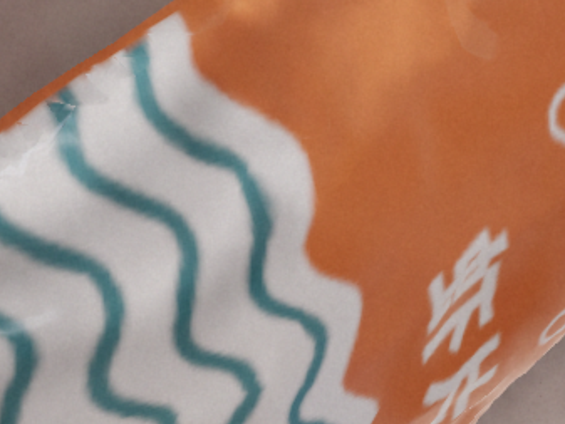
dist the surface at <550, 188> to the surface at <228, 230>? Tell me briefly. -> ~4.2 centimetres
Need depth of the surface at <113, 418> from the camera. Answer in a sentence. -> I'd say 9.3 centimetres.
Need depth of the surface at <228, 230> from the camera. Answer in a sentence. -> The camera is 9.2 centimetres from the surface at <228, 230>.
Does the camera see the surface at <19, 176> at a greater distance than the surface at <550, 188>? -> No.
